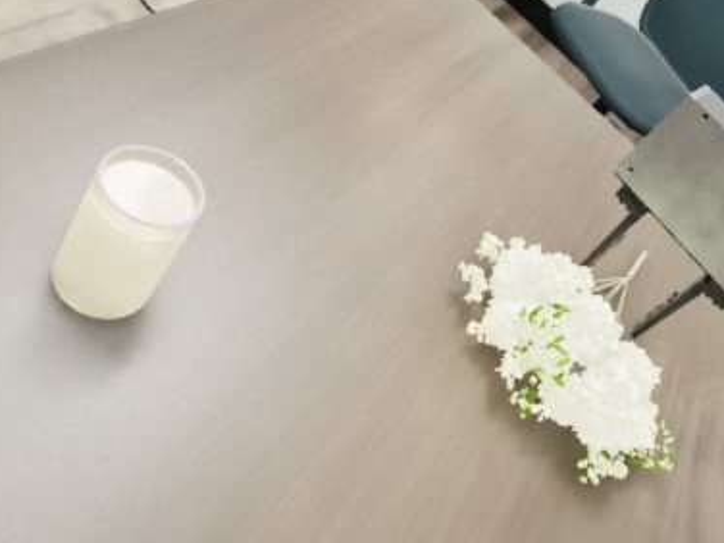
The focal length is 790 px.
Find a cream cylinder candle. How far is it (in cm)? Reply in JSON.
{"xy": [97, 247], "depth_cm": 38.2}
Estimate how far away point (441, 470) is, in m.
0.491
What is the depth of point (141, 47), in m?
0.565
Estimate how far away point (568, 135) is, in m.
0.883
